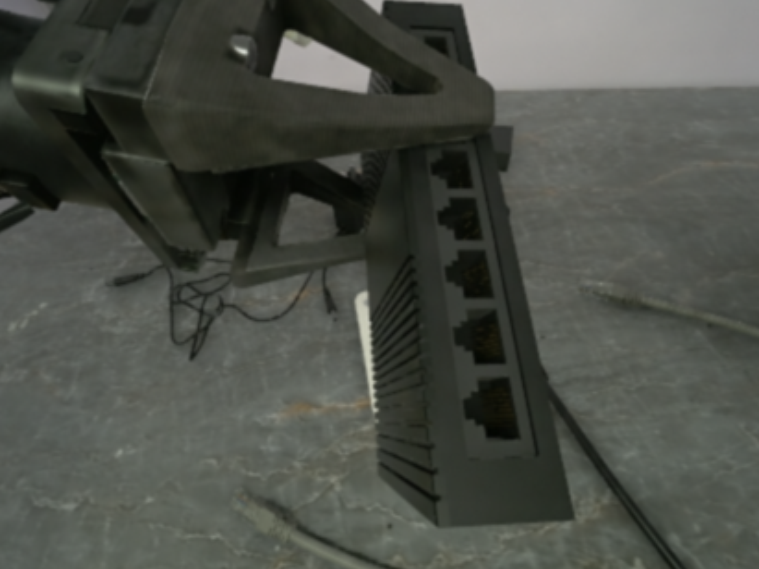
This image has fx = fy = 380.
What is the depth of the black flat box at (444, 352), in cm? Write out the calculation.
Actual size ≈ 8.1 cm
Edge pixels: (400, 150), (483, 526)
Apparent size = √((483 − 400)² + (526 − 150)²) = 385 px
Distance = focal length × actual size / apparent size = 380 × 8.1 / 385 = 8.0 cm
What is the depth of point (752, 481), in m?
0.22
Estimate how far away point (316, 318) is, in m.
0.32
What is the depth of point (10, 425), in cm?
29.7
